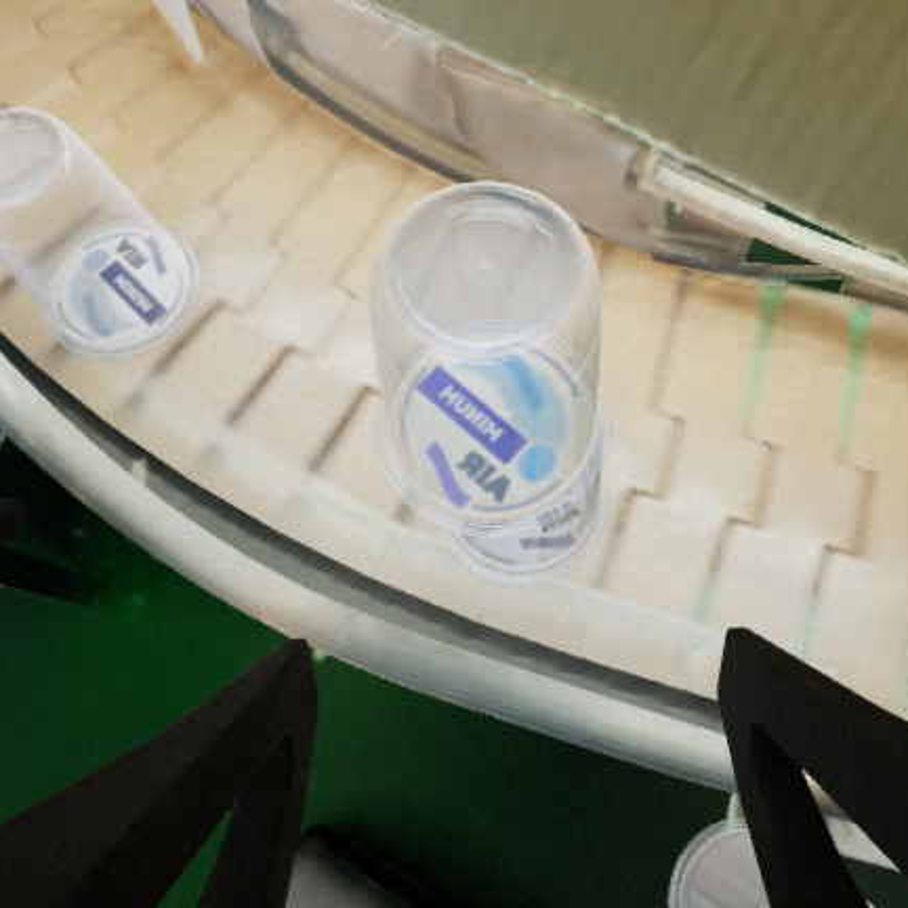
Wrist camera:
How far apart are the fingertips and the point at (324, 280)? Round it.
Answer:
25 centimeters.
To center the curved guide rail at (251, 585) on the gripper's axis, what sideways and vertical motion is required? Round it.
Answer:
Go 8 centimeters to the left and 5 centimeters down.
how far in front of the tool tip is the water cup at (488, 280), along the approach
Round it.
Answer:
6 centimeters along the approach axis.
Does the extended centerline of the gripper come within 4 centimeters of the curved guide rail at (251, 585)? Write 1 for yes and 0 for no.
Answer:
0
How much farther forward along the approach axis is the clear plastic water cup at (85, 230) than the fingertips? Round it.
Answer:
18 centimeters along the approach axis.
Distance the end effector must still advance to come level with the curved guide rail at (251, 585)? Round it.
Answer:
That'd be 10 centimeters.
